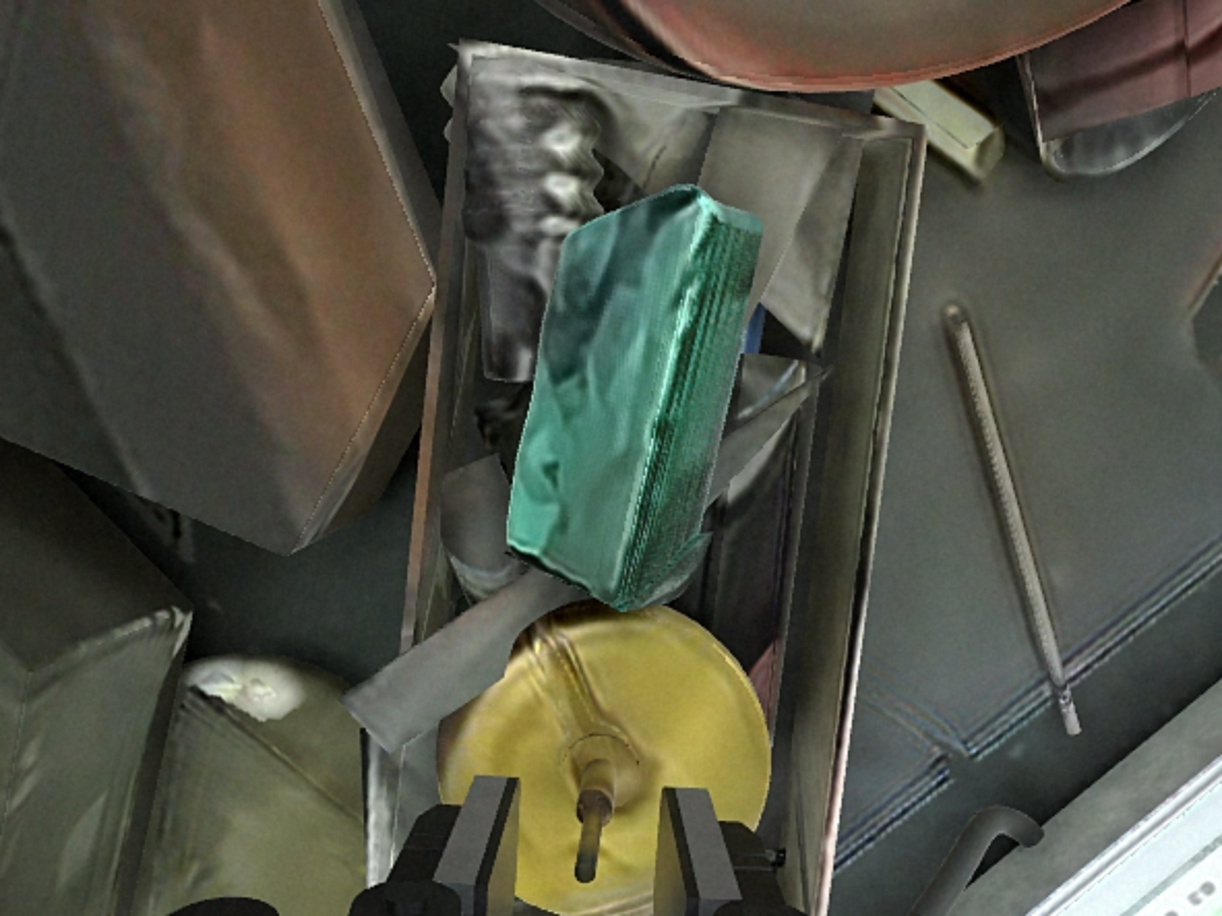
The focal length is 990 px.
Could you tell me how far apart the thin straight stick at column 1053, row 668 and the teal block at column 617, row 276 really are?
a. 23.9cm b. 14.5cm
b
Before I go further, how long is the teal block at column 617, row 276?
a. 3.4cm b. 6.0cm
b
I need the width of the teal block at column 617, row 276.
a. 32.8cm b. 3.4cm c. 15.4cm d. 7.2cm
b
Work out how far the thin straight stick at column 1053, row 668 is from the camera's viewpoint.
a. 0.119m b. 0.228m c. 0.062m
b
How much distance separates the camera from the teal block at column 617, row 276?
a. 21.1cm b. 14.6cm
b
